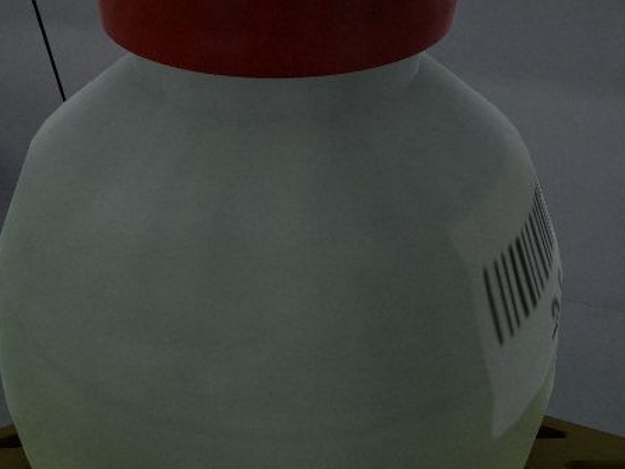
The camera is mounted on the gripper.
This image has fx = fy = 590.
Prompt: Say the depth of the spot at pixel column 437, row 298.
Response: 39 millimeters.

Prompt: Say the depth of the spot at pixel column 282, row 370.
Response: 37 millimeters.

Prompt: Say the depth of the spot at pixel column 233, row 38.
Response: 34 millimeters.

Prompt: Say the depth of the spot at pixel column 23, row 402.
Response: 46 millimeters.

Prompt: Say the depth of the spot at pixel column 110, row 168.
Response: 41 millimeters.

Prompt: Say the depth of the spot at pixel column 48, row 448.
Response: 45 millimeters.

